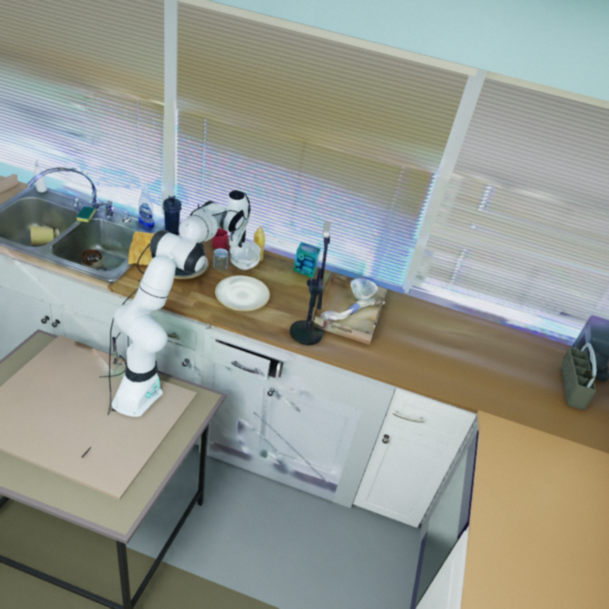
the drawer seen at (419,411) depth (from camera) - 8.5 ft.
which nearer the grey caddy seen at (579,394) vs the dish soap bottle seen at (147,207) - The grey caddy.
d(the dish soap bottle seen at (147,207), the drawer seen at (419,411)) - 5.6 ft.
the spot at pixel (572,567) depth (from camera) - 6.6 ft.
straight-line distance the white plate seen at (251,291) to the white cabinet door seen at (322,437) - 2.6 ft.
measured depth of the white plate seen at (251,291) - 9.4 ft.
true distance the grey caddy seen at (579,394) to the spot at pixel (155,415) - 5.9 ft.
